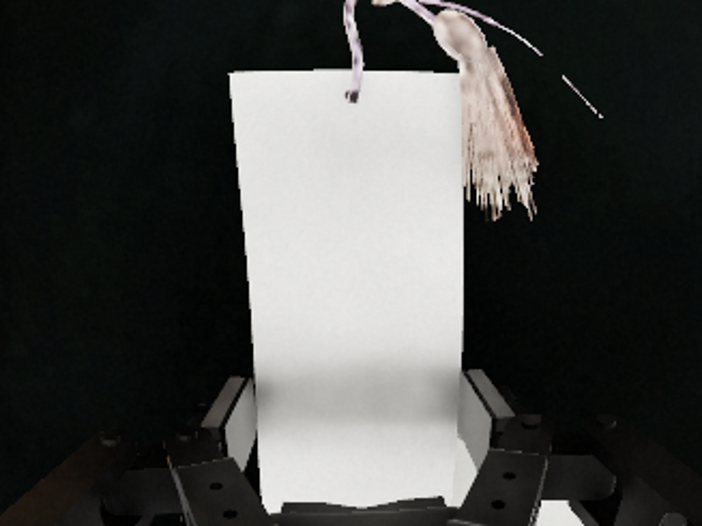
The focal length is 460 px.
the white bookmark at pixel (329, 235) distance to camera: 13.9 centimeters
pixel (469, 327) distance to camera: 20.6 centimeters
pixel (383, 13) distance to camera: 18.6 centimeters
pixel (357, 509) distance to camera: 7.9 centimeters
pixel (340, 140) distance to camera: 13.4 centimeters
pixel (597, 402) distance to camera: 21.3 centimeters
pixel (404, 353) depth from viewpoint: 14.4 centimeters
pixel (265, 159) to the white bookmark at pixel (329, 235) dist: 3.0 centimeters
